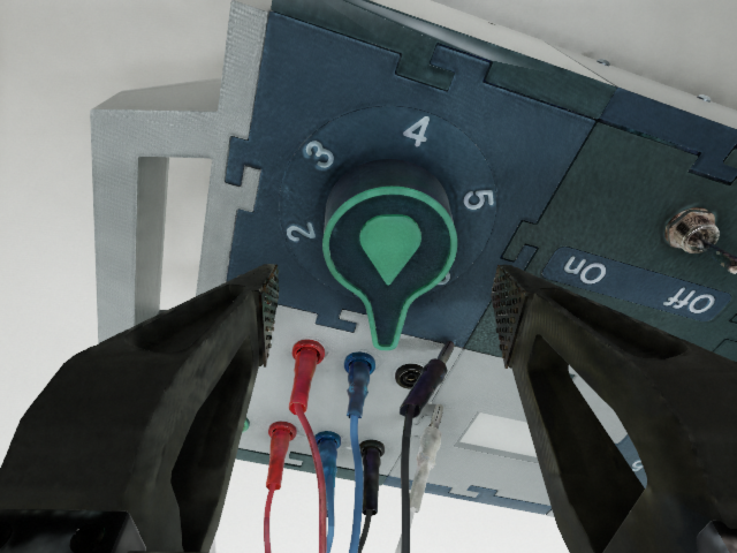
What distance is the black patch cable at column 404, row 521 from the camera at? Tell me briefly.
=> Around 145 mm.
what's the real distance the black patch cable at column 404, row 521 to point column 118, row 429
Tell me briefly.
=> Roughly 104 mm.
Where along the depth axis is the red patch cable at column 319, row 463, counting from the camera? Tell me briefly.
=> Depth: 163 mm.
From the viewpoint of this shot, is point column 250, row 188 under 210 mm away? (yes/no)
=> yes
